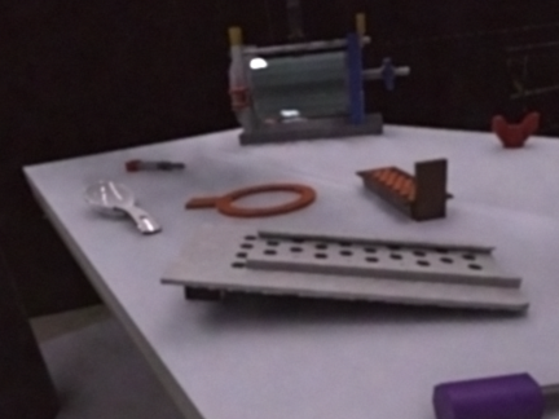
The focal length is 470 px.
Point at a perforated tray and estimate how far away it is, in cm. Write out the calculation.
Location: (260, 257)
Opposite edges: (173, 260), (504, 271)
Apparent size = sqrt((504 - 173)^2 + (271 - 260)^2) = 331 px
Real size: about 16.3 cm
Depth = focal length * real size / apparent size = 470 * 16.3 / 331 = 23.1 cm
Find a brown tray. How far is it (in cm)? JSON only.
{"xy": [432, 198], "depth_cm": 32.5}
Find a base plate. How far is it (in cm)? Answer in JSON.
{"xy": [269, 136], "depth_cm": 68.7}
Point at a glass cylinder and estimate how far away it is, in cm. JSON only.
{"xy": [293, 78], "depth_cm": 66.4}
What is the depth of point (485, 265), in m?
0.239
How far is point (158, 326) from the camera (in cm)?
22.9
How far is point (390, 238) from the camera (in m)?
0.252
